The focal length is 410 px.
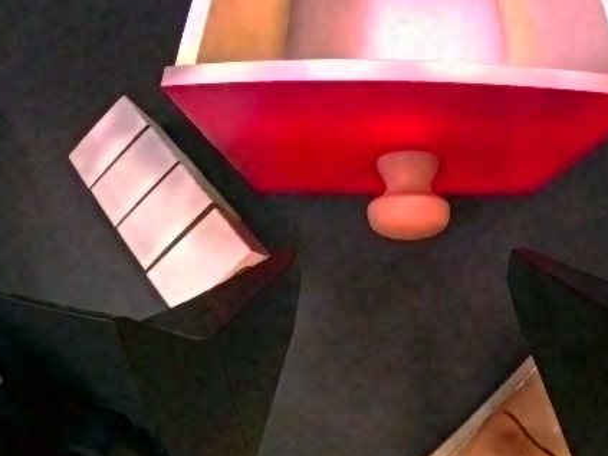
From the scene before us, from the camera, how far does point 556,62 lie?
110 mm

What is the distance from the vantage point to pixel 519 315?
0.311 feet

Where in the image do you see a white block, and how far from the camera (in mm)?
(191, 194), 151 mm

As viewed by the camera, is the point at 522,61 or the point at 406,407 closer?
the point at 522,61

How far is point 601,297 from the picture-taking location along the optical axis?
0.063 meters

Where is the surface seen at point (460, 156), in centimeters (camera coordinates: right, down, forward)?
(4.7, -2.1, 11.7)

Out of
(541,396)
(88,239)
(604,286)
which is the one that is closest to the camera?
(604,286)

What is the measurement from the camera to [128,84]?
0.684 feet

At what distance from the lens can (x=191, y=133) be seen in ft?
0.646

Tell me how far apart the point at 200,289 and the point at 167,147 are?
56mm

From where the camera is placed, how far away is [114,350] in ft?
0.137

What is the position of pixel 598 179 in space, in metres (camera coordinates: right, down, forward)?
(0.141, -0.020, 0.163)

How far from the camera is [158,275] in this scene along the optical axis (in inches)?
5.81

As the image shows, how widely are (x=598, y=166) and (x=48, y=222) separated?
0.951 ft

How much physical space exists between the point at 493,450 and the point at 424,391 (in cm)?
4.4

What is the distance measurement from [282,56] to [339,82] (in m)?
0.108

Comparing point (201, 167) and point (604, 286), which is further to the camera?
point (201, 167)

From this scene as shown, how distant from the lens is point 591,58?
87 mm
